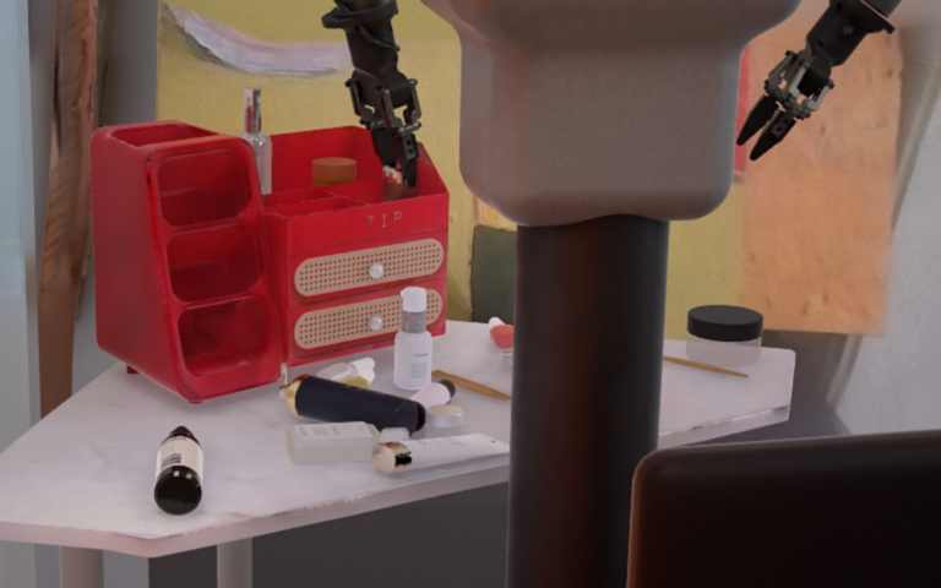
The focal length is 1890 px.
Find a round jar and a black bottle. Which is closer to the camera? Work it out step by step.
Round jar: at (751, 354), depth ≈ 206.9 cm
Black bottle: at (188, 458), depth ≈ 162.7 cm
Comparison: 162.7 < 206.9
Answer: black bottle
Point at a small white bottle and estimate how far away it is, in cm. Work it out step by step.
Position in the image: (414, 347)
Edges: (413, 333), (413, 389)
Apparent span = 389 - 333 = 56 px
Actual span ≈ 5.9 cm
Distance = focal length * actual span / apparent span = 1890 * 5.9 / 56 = 199.1 cm
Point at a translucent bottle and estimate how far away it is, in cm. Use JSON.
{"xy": [333, 441], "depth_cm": 172.8}
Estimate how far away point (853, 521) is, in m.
1.057
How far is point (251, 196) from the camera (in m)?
1.910
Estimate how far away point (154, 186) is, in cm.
183.5
